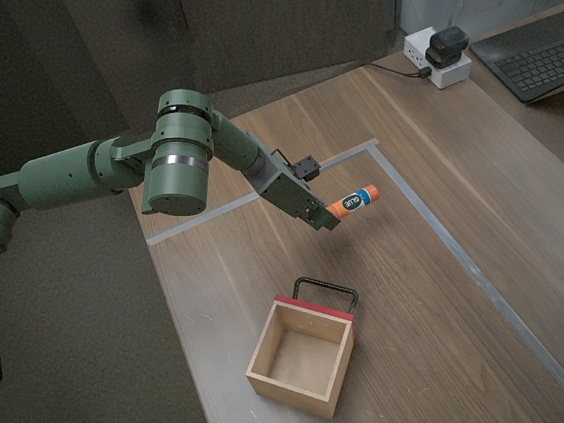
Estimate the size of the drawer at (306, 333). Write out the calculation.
True size ≈ 18.8 cm
Edge pixels: (286, 404), (321, 281)
Apparent size = √((321 − 286)² + (404 − 281)²) = 128 px
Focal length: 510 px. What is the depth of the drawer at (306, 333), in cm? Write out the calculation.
Distance = focal length × true size / apparent size = 510 × 18.8 / 128 = 74.9 cm
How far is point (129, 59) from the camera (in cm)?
206.2
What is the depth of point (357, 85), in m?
1.093
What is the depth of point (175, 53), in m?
2.102
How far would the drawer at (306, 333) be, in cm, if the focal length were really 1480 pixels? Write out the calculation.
Distance = focal length × true size / apparent size = 1480 × 18.8 / 128 = 217.4 cm
